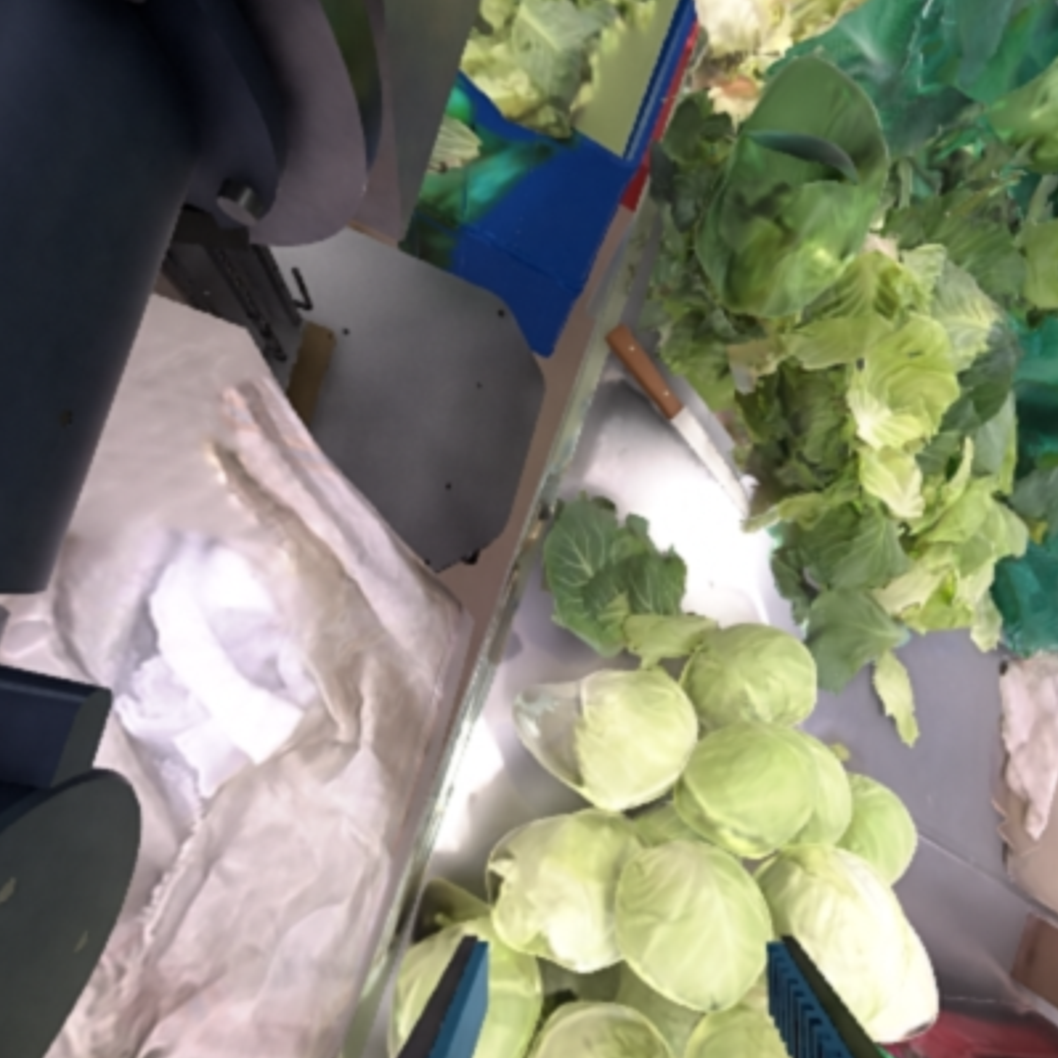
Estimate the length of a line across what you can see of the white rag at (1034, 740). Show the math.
Actual span ≈ 27.0 cm
Edge pixels: (1021, 856), (1044, 660)
Span in pixels = √((1044 − 1021)² + (856 − 660)²) = 197 px
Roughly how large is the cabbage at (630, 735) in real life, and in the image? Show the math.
Actual span ≈ 14.2 cm
Edge pixels: (536, 756), (697, 722)
Span in pixels = √((697 − 536)² + (756 − 722)²) = 165 px
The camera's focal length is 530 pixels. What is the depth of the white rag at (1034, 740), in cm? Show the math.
Depth = focal length × actual span ÷ span in pixels = 530 × 27.0 ÷ 197 = 72.6 cm
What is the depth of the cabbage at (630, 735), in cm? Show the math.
Depth = focal length × actual span ÷ span in pixels = 530 × 14.2 ÷ 165 = 45.6 cm
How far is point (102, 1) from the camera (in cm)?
10.3
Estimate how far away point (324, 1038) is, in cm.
51.0
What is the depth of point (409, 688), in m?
0.56
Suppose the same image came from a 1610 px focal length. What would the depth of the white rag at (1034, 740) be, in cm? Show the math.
Depth = focal length × actual span ÷ span in pixels = 1610 × 27.0 ÷ 197 = 220.7 cm
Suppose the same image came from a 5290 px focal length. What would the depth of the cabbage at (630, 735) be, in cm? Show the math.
Depth = focal length × actual span ÷ span in pixels = 5290 × 14.2 ÷ 165 = 455.3 cm
